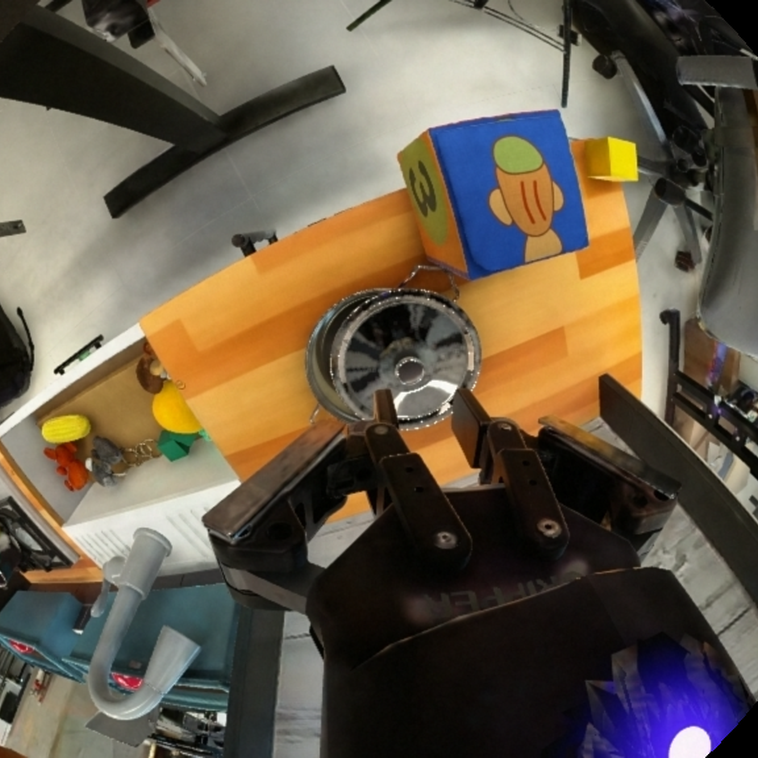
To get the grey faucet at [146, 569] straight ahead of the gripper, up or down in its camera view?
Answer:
down
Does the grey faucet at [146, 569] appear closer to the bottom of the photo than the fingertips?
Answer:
yes
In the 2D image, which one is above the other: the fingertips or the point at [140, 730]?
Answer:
the fingertips
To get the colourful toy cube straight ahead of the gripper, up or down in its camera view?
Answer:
up
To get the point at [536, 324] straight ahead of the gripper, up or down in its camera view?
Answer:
up
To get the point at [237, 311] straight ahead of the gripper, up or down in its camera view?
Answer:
up
